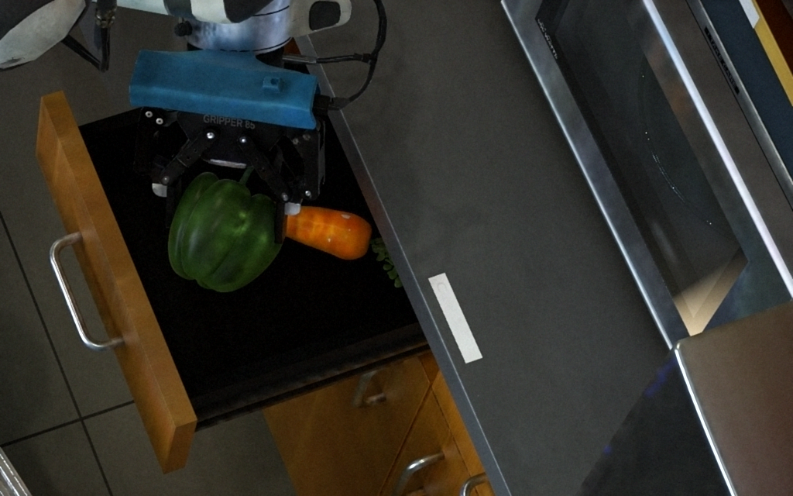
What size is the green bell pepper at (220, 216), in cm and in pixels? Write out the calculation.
Real span ≈ 9.1 cm
Edge pixels: (215, 175), (231, 291)
Span in the image = √((231 - 215)² + (291 - 175)²) = 117 px
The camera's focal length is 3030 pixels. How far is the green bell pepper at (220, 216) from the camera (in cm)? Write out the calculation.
Depth = focal length · real span / span in the image = 3030 · 9.1 / 117 = 235.7 cm
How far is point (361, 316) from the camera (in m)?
2.49
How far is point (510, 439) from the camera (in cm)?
233.5
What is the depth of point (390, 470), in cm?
271.8
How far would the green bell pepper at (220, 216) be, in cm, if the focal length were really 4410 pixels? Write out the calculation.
Depth = focal length · real span / span in the image = 4410 · 9.1 / 117 = 343.0 cm
